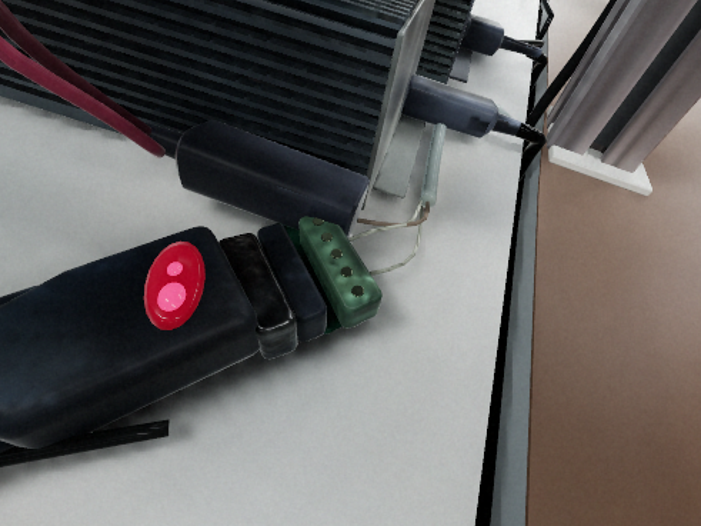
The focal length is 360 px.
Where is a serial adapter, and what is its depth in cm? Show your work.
Position in the image: (162, 295)
Endpoints: (61, 273), (119, 418)
Size in the image = √((119 - 61)² + (418 - 273)²) = 156 px
Real size ≈ 2.9 cm
Distance from the camera = focal length · real size / size in the image = 360 · 2.9 / 156 = 6.7 cm
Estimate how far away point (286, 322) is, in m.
0.07
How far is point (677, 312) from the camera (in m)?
0.12
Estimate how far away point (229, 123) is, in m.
0.10
